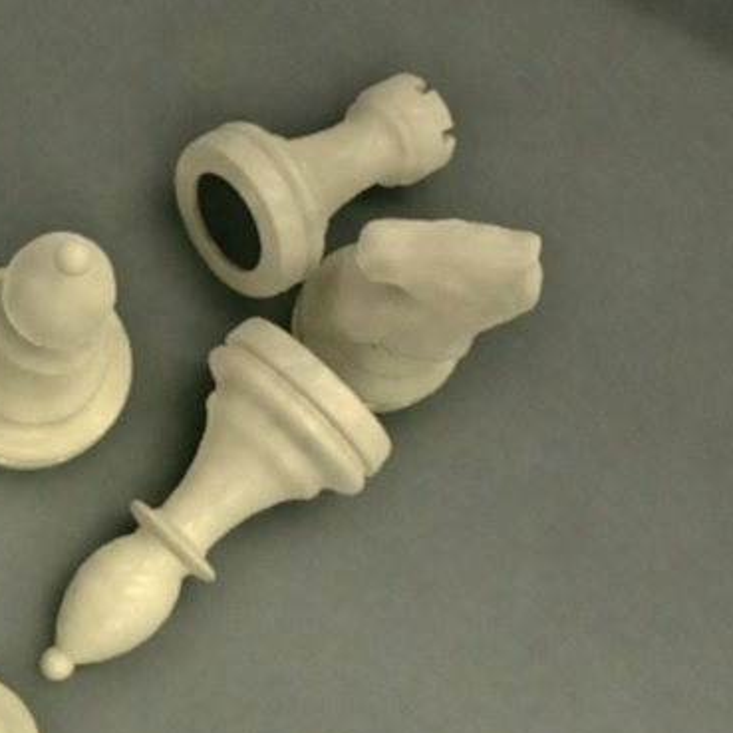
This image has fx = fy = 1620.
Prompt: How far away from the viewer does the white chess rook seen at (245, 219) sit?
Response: 160 mm

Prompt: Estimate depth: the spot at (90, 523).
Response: 159 mm

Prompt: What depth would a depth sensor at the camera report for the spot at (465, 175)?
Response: 182 mm

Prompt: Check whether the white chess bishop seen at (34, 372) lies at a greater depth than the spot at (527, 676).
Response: no

